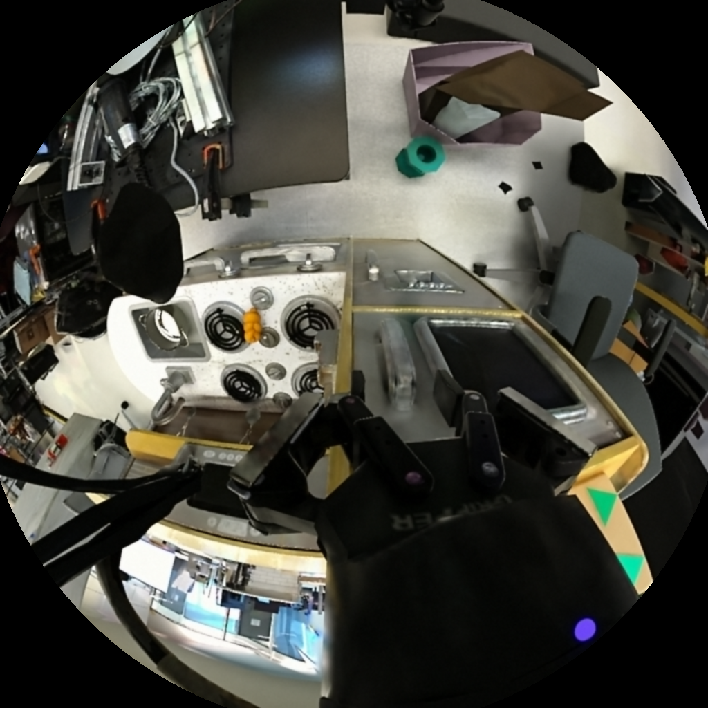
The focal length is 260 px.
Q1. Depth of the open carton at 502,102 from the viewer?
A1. approx. 283 millimetres

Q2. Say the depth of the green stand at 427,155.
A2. approx. 658 millimetres

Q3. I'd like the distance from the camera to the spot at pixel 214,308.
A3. approx. 517 millimetres

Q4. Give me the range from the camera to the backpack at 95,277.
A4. approx. 777 millimetres

